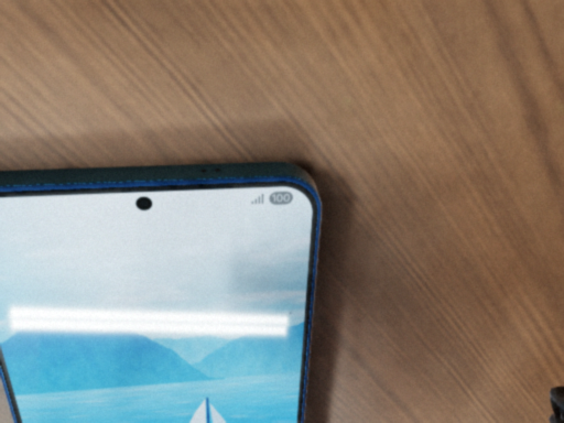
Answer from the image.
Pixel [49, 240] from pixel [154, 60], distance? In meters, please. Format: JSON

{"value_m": 0.045}

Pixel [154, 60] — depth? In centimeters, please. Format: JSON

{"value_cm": 12.6}

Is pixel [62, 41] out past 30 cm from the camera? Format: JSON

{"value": false}

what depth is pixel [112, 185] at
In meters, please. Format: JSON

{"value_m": 0.130}

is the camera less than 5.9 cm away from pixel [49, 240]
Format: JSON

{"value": false}

